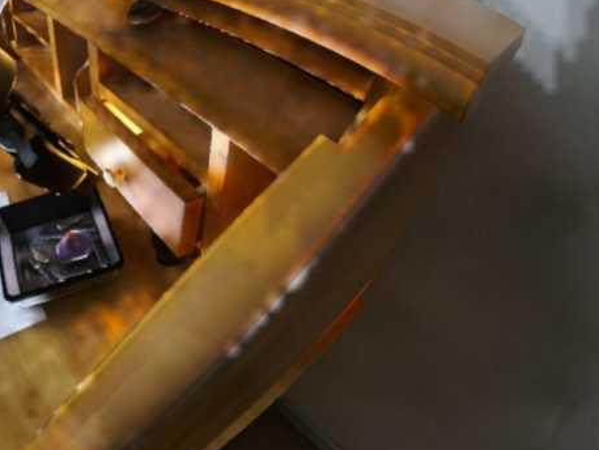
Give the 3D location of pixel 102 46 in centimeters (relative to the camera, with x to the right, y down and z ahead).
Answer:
(-12.3, -11.5, 19.4)

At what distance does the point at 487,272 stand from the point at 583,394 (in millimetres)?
264

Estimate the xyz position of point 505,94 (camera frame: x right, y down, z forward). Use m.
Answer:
(0.217, -0.125, 0.326)

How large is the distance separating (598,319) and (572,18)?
33.8cm

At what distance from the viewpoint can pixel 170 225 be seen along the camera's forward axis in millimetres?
315

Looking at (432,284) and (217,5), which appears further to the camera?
(432,284)

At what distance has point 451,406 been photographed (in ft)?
1.952

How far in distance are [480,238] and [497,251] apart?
0.028m

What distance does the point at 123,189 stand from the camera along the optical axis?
0.358m

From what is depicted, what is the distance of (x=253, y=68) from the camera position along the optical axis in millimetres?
162

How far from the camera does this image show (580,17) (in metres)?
0.236

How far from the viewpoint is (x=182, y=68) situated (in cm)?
17.1

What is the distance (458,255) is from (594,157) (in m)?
0.216

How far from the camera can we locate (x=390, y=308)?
58.7cm

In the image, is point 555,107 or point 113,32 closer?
point 113,32

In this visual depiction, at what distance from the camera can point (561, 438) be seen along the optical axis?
1.479 feet

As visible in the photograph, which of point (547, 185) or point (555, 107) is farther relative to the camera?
point (547, 185)

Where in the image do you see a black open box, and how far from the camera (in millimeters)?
[11,229], 443 millimeters
